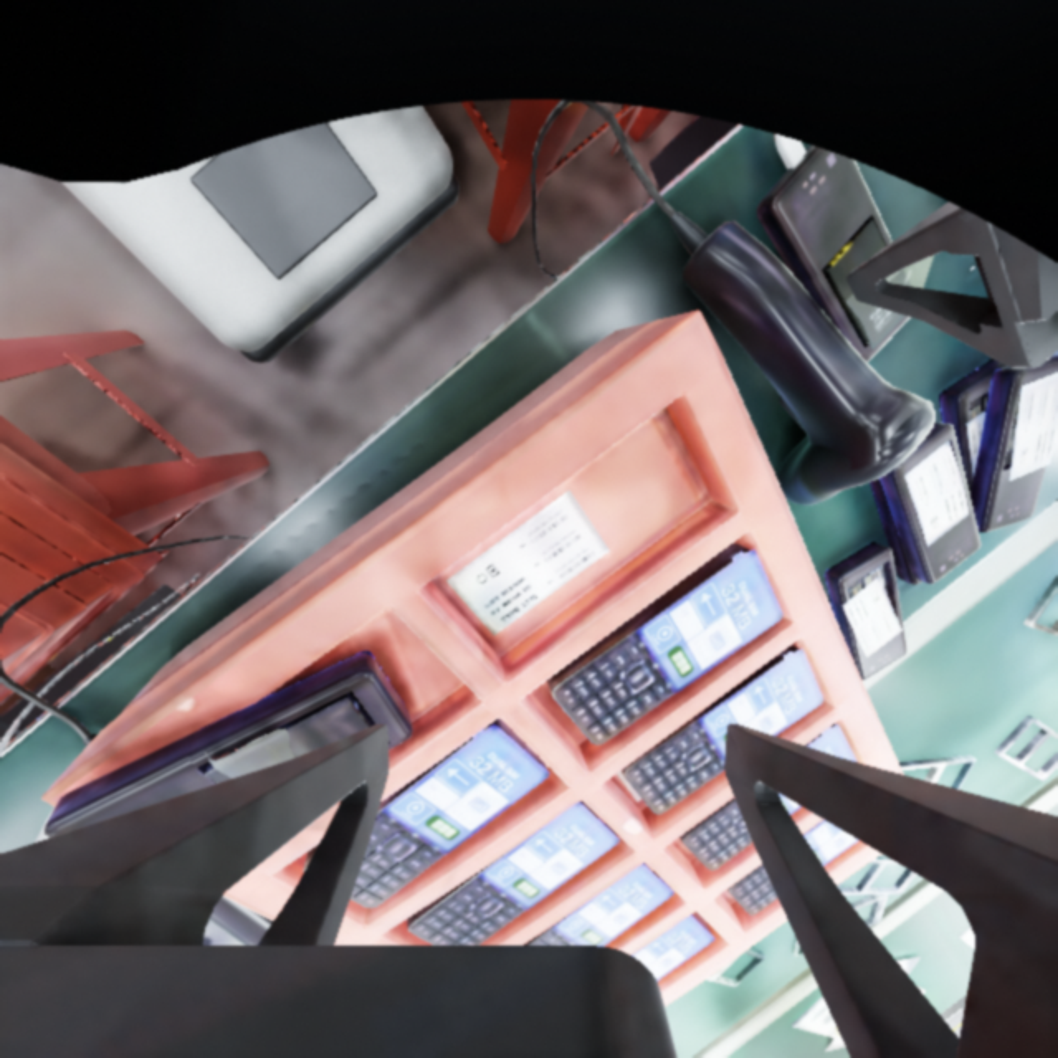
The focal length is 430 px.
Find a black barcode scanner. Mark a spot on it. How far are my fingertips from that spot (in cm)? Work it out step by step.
Where the fingertips would meet: pixel (557, 746), depth ≈ 11.4 cm
Black barcode scanner: pixel (835, 404), depth ≈ 20.6 cm
Ahead = object depth - fingertip depth = 20.6 - 11.4 = 9.2 cm
Right of the fingertips ≈ 14.0 cm
Down from the fingertips ≈ -11.8 cm
Total distance = √(ahead² + right² + down²) = √(9.2² + 14.0² + (-11.8)²) = 20.5 cm
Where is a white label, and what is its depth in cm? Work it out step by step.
Location: (539, 571)
Edge pixels: (470, 608), (590, 520)
Apparent span = √((590 - 470)² + (608 - 520)²) = 149 px
Physical span ≈ 6.4 cm
Distance from the camera = focal length × physical span / apparent span = 430 × 6.4 / 149 = 18.5 cm
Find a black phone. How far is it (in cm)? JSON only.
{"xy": [478, 919], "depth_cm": 23.0}
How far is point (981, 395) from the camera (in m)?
0.279
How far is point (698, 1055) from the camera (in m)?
0.534
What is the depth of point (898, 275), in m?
0.236
